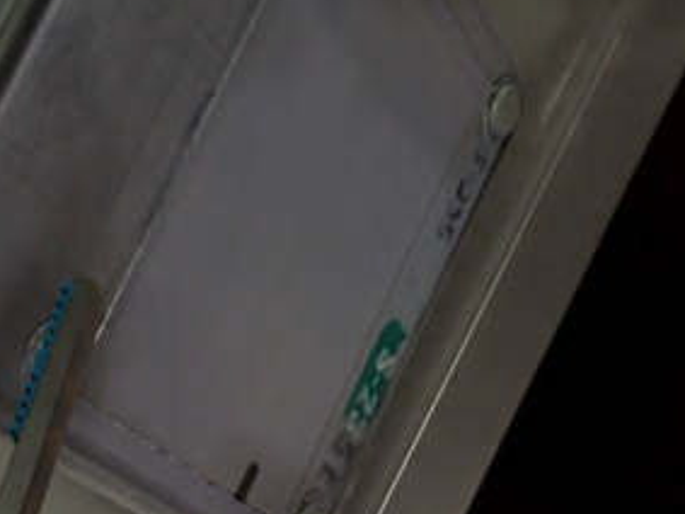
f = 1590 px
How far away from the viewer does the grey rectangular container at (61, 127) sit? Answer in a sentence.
It's roughly 45.3 cm from the lens.
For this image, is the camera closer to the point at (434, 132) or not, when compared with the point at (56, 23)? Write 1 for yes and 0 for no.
0
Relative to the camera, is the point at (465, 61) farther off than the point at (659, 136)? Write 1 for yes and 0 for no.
0
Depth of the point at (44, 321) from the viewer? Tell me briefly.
About 46.9 cm.
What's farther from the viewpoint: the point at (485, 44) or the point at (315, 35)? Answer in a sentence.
The point at (485, 44) is more distant.
